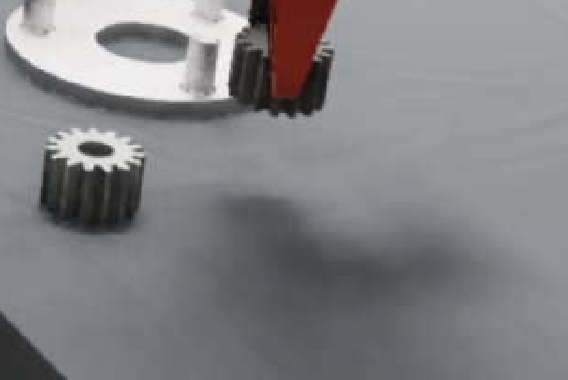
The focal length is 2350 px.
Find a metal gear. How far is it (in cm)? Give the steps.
Location: (106, 167)
Endpoints: (42, 170), (142, 183)
Apparent size = √((142 − 42)² + (183 − 170)²) = 101 px
Actual size ≈ 4.2 cm
Depth = focal length × actual size ÷ apparent size = 2350 × 4.2 ÷ 101 = 97.7 cm
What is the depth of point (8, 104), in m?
1.069
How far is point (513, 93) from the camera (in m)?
1.172
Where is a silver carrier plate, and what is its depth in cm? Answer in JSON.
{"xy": [71, 65], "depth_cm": 110.0}
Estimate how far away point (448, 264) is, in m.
0.986
